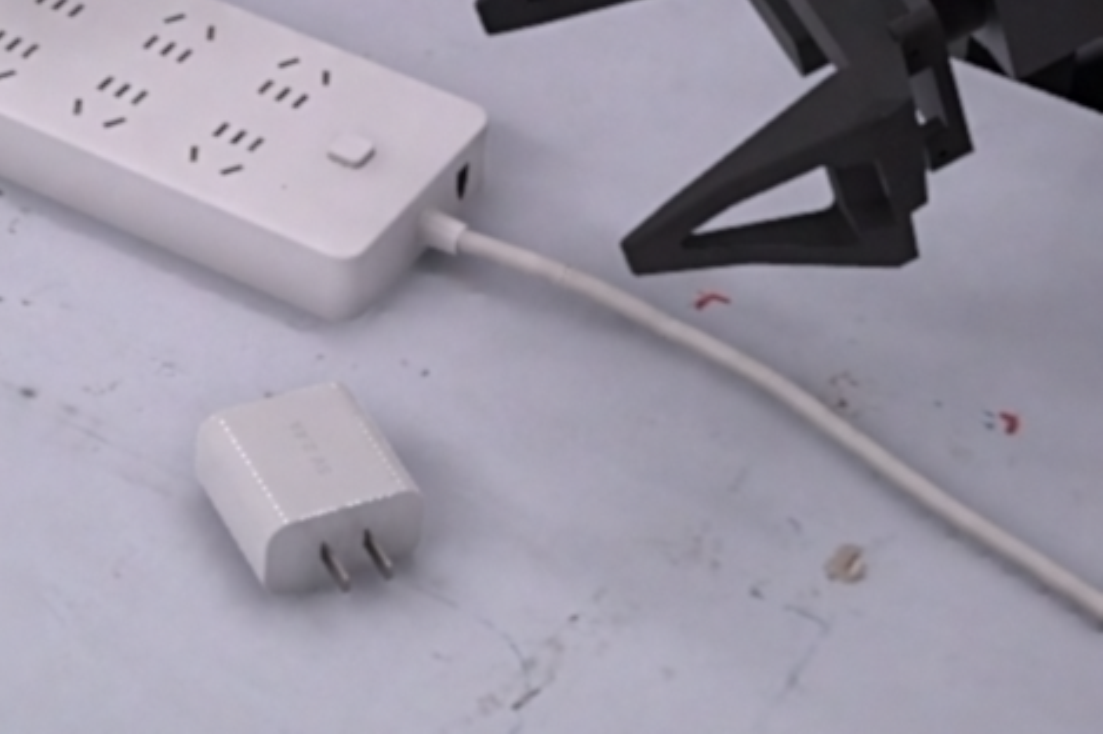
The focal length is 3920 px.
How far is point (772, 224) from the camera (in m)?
1.07
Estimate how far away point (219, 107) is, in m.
1.22
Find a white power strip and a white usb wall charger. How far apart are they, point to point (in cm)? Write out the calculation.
White power strip: pixel (313, 125), depth ~ 121.0 cm
White usb wall charger: pixel (302, 452), depth ~ 109.3 cm
Gap in the image plane ~ 8.9 cm
Depth gap = 121.0 - 109.3 = 11.7 cm
Distance = sqrt(gap in the image plane**2 + depth gap**2) = sqrt(8.9**2 + 11.7**2) = 14.7 cm
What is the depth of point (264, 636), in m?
1.08
